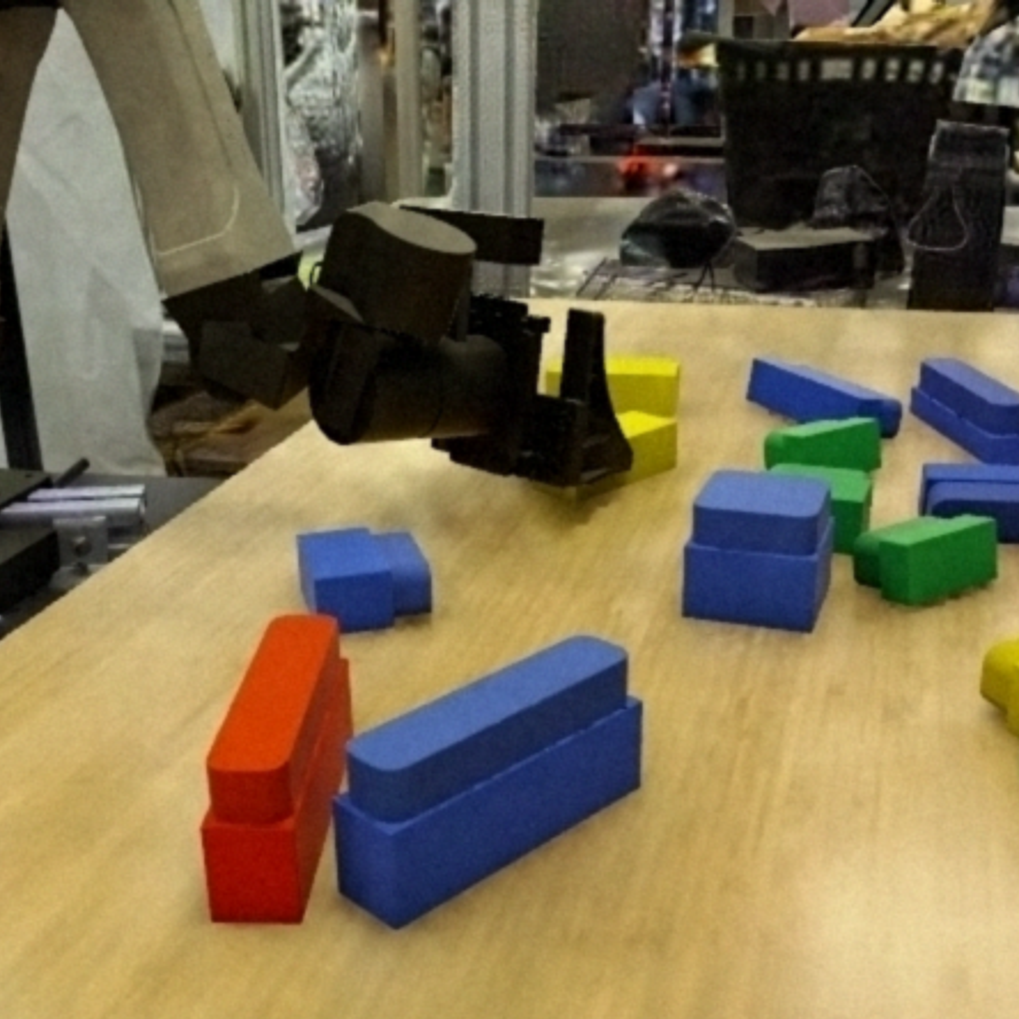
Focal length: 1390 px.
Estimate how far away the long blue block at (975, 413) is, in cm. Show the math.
Real span ≈ 5.1 cm
Opposite edges: (959, 445), (995, 378)
Apparent span = sqrt((995 - 959)^2 + (445 - 378)^2) = 76 px
Depth = focal length * real span / apparent span = 1390 * 5.1 / 76 = 93.3 cm
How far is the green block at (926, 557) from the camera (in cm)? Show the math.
Real span ≈ 7.4 cm
Opposite edges: (854, 578), (995, 538)
Apparent span = sqrt((995 - 854)^2 + (578 - 538)^2) = 147 px
Depth = focal length * real span / apparent span = 1390 * 7.4 / 147 = 70.0 cm
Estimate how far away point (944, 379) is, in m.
0.946
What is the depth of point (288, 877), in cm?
46.2
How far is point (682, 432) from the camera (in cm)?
97.7
